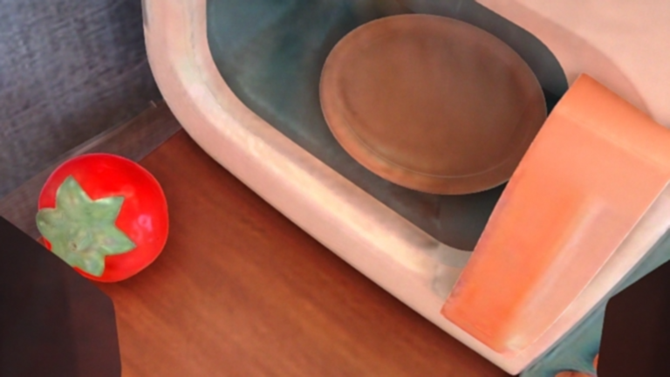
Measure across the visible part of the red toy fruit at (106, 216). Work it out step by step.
True size ≈ 4.1 cm
Endpoints: (51, 174), (157, 255)
Size in the image = sqrt((157 - 51)^2 + (255 - 174)^2) = 133 px
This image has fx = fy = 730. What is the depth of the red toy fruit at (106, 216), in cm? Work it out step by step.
Distance = focal length * true size / size in the image = 730 * 4.1 / 133 = 22.5 cm
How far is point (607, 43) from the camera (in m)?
0.14
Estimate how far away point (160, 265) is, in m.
0.25
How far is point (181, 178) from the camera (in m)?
0.27
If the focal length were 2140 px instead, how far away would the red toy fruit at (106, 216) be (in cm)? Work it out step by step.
Distance = focal length * true size / size in the image = 2140 * 4.1 / 133 = 66.0 cm
